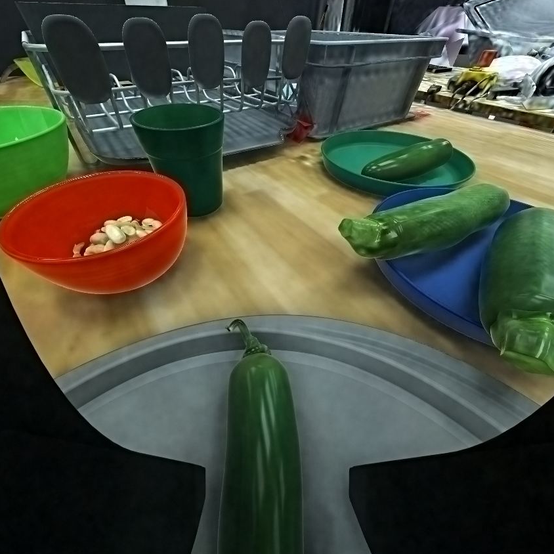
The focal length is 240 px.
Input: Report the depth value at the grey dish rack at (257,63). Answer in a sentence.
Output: In this image, the depth of the grey dish rack at (257,63) is roughly 286mm.
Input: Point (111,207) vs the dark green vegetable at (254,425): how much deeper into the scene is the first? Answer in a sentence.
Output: The additional distance from the camera to point (111,207), beyond the dark green vegetable at (254,425), is 105mm.
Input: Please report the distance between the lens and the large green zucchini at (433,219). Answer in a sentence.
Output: By my estimate, the large green zucchini at (433,219) is 166mm from the camera.
